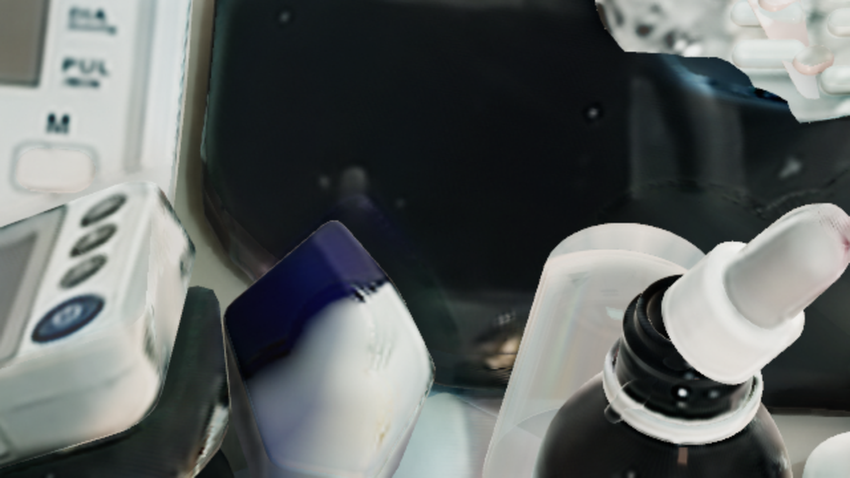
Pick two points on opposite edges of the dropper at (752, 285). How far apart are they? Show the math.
Actual size ≈ 2.2 cm
Opposite edges: (718, 245), (797, 338)
Size in the image = √((797 - 718)² + (338 - 245)²) = 122 px
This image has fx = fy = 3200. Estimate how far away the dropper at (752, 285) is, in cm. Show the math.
Distance from the camera = focal length × actual size / size in the image = 3200 × 2.2 / 122 = 57.7 cm
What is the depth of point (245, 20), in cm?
77.1
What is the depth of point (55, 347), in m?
0.619
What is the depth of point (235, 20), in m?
0.770
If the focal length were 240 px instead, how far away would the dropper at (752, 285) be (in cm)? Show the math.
Distance from the camera = focal length × actual size / size in the image = 240 × 2.2 / 122 = 4.3 cm
